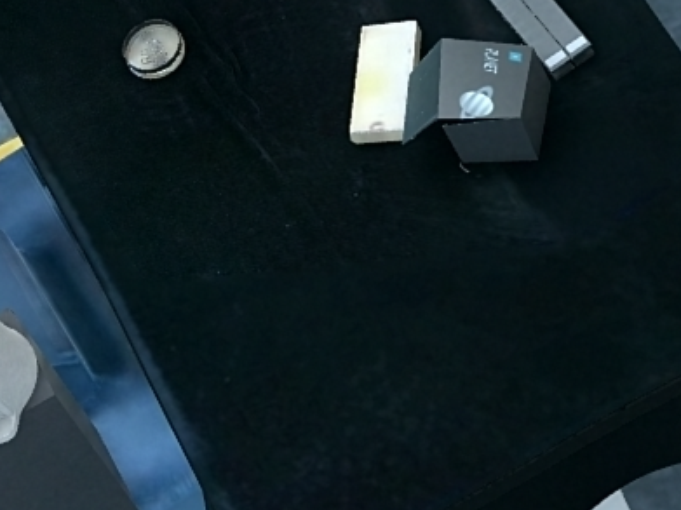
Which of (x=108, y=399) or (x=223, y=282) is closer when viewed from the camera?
(x=223, y=282)

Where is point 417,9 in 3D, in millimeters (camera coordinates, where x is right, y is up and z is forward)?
(92, 296, 4250)

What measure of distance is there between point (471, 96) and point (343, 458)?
441 millimetres

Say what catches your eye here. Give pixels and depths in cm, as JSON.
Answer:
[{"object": "round tin", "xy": [166, 32], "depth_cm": 432.9}, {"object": "dark grey cardboard box", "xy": [507, 127], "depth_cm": 404.2}]

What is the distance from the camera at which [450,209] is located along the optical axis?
409.9cm

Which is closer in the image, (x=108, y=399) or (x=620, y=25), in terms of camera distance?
(x=620, y=25)

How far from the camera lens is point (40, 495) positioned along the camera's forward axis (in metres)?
4.263

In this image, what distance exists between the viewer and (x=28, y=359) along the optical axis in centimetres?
412.8

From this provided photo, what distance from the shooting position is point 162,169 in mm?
4232

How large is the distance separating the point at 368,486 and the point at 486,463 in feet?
0.447

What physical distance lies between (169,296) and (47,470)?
0.892 feet

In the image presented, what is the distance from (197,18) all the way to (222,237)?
0.319 m

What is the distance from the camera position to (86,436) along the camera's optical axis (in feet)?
13.884

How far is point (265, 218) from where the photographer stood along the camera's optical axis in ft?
13.647

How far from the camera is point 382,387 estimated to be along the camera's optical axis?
13.145ft

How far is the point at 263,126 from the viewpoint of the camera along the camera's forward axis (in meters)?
4.225

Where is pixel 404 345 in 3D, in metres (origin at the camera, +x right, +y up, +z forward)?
(0.073, -0.103, 4.026)

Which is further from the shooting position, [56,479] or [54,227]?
[54,227]
